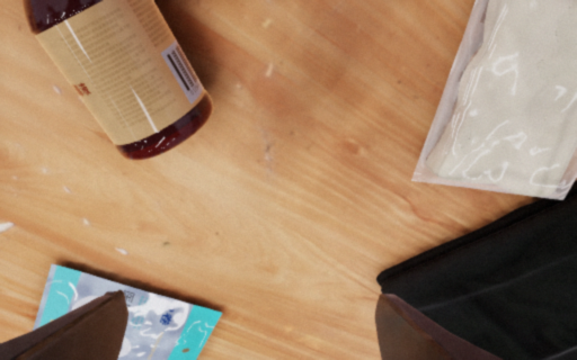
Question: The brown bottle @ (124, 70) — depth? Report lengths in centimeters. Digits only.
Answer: 16.0

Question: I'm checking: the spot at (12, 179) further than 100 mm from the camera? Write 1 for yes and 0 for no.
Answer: 1

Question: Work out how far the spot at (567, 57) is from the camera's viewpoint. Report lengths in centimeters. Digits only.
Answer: 19.3

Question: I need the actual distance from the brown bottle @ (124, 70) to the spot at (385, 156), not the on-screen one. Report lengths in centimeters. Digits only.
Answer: 13.3

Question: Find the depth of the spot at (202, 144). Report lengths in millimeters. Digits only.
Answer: 225

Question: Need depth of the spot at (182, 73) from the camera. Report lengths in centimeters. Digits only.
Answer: 17.5

